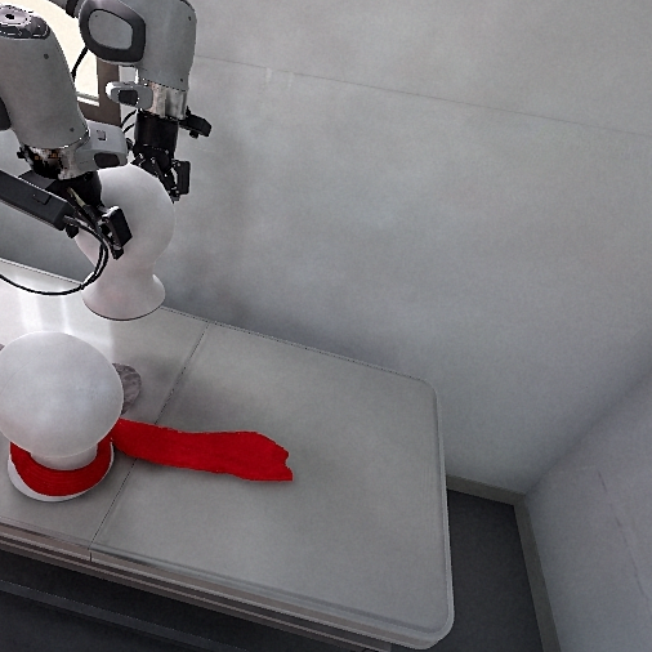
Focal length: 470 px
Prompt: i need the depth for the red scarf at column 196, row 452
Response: Approximately 0.844 m.

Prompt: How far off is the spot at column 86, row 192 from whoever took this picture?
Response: Roughly 0.672 m.

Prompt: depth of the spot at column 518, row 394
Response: The depth is 1.511 m.

